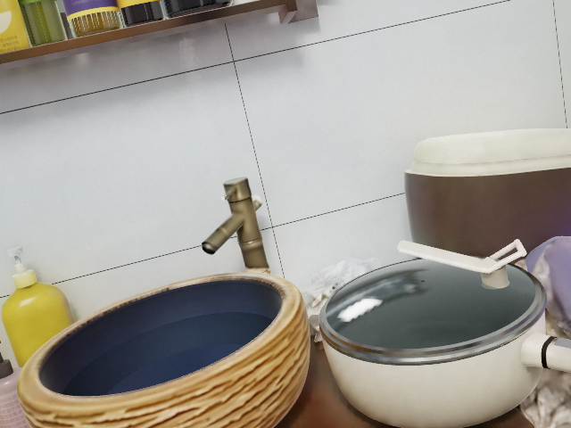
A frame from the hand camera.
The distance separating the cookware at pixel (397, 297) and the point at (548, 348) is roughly 185 mm.
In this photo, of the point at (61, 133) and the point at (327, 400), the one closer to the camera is the point at (327, 400).
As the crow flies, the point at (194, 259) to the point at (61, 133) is 321 mm.
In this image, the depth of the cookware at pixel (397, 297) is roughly 755 mm.
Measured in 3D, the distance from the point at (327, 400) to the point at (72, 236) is 533 mm.
